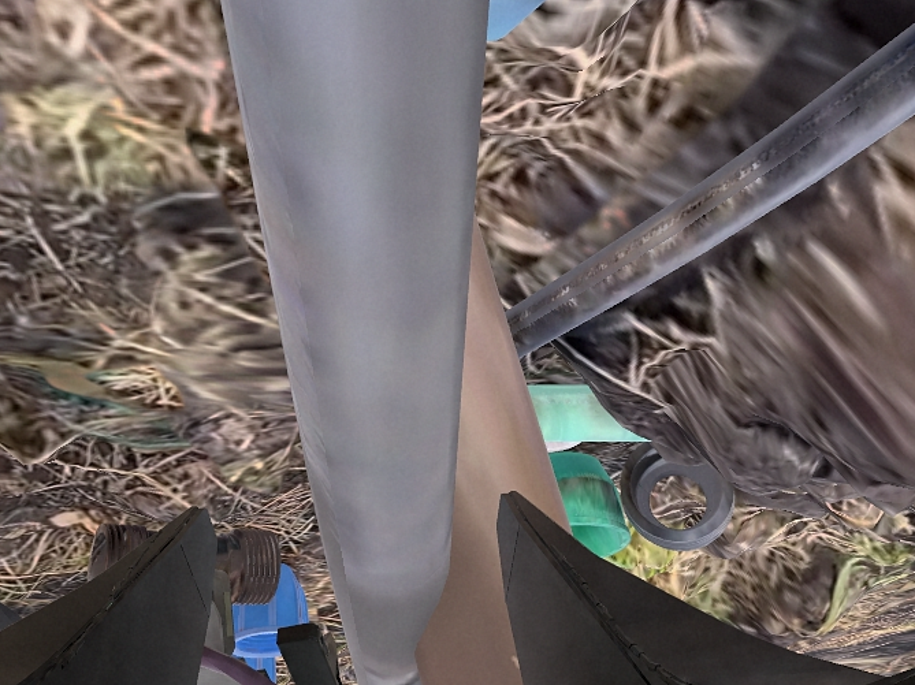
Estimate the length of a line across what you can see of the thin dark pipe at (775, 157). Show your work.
Actual size ≈ 1.7 cm
Endpoints: (762, 138), (799, 191)
Size in pixels = √((799 - 762)² + (191 - 138)²) = 65 px
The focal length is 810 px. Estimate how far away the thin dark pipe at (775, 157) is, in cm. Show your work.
Depth = focal length · actual size / size in pixels = 810 · 1.7 / 65 = 21.2 cm
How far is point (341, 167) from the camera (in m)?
0.09
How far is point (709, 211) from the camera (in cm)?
22.7
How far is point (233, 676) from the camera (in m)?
0.30
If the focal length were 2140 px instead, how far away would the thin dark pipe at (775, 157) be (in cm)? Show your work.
Depth = focal length · actual size / size in pixels = 2140 · 1.7 / 65 = 56.0 cm
